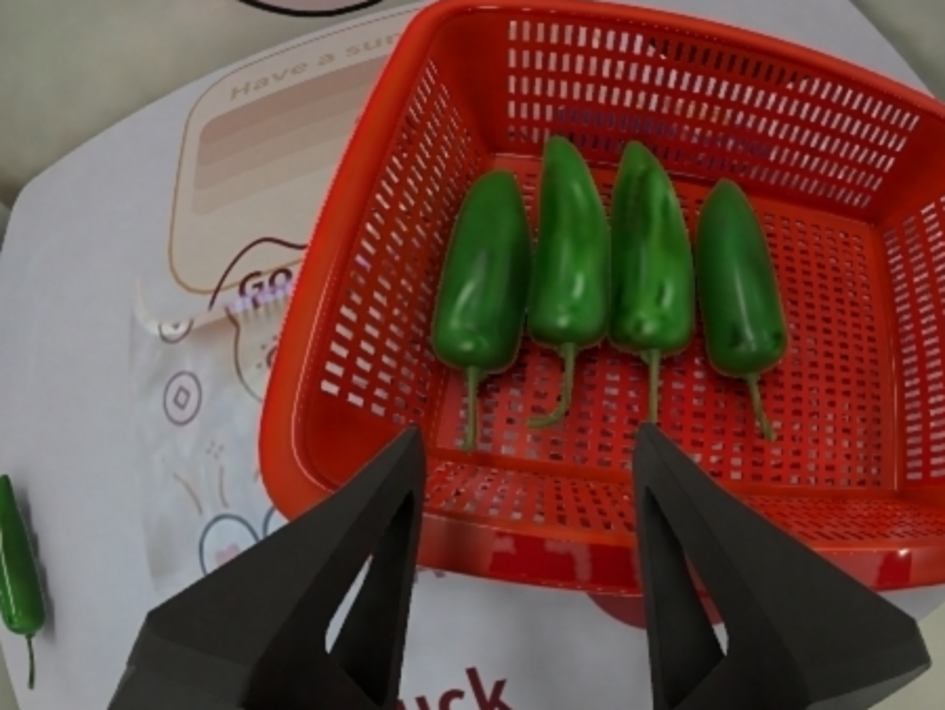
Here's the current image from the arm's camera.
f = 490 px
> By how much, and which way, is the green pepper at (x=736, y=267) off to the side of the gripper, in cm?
9.8 cm right, roughly.
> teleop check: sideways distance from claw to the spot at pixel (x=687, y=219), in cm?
9.2 cm right.
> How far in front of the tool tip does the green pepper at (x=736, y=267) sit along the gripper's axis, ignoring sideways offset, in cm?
12.4 cm from the fingertips.
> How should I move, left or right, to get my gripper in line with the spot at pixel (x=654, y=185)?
Right.
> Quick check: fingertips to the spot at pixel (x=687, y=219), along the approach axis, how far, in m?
0.192 m more.
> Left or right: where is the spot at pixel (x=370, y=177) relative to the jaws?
Left, that's it.
